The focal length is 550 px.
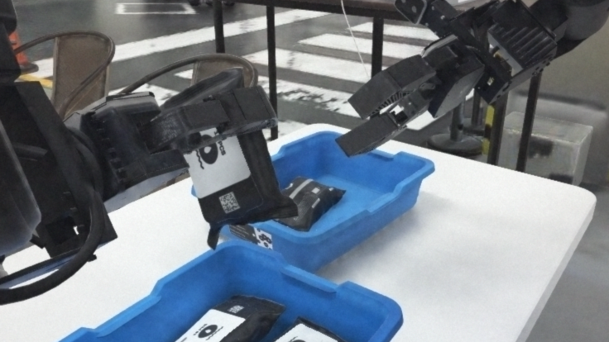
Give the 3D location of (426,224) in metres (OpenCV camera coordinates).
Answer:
(0.187, 0.082, 0.845)

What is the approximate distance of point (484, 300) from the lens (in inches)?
26.56

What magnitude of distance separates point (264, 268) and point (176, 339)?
121 mm

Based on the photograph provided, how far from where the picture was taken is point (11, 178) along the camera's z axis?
0.516 ft

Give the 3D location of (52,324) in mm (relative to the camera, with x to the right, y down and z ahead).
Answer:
(-292, 178, 641)

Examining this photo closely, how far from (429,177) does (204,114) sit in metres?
0.72

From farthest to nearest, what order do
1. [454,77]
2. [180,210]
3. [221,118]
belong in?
[180,210], [454,77], [221,118]

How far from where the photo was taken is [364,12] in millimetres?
1748

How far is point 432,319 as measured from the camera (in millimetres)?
643

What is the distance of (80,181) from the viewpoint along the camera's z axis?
0.29 meters

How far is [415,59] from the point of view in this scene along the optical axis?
0.54 metres

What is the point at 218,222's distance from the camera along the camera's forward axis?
16.76 inches

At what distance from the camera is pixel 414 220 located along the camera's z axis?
85.5 cm

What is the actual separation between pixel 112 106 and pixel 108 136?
17mm

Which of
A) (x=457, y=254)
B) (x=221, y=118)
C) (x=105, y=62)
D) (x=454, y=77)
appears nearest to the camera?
(x=221, y=118)

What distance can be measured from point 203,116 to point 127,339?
31.2 centimetres

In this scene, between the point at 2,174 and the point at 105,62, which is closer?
the point at 2,174

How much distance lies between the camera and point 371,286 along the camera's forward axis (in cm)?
70.3

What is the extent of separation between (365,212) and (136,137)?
457 millimetres

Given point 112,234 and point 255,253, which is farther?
point 255,253

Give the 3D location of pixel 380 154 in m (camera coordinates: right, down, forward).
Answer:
(0.127, -0.027, 0.921)

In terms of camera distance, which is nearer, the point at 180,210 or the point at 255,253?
the point at 255,253

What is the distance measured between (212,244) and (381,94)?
0.21 meters
